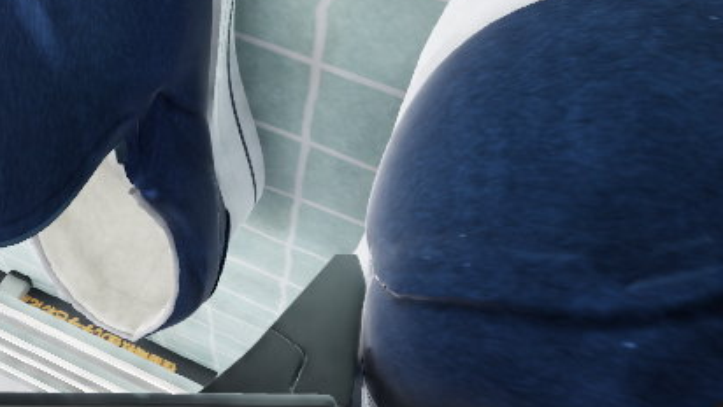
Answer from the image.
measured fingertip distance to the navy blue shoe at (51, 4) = 8 cm
